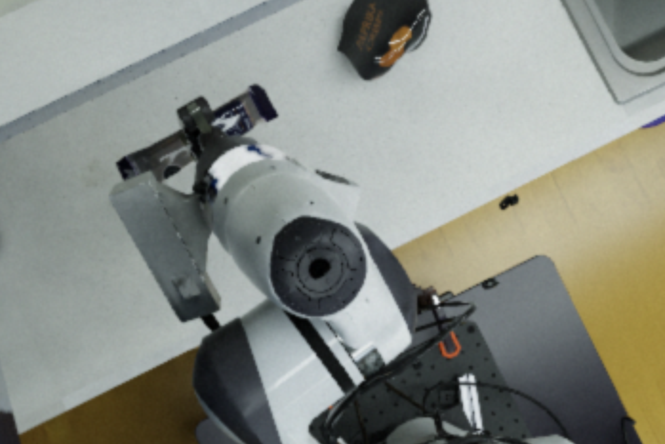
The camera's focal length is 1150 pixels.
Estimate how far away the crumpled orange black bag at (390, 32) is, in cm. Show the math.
Actual size: about 12.5 cm
Opposite edges: (343, 22), (424, 39)
Size in the image = sqrt((424 - 343)^2 + (39 - 22)^2) = 83 px
Distance from the camera = focal length * actual size / size in the image = 1150 * 12.5 / 83 = 173.2 cm
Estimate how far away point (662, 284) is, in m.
2.64
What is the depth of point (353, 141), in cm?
174.2
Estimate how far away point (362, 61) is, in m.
1.70
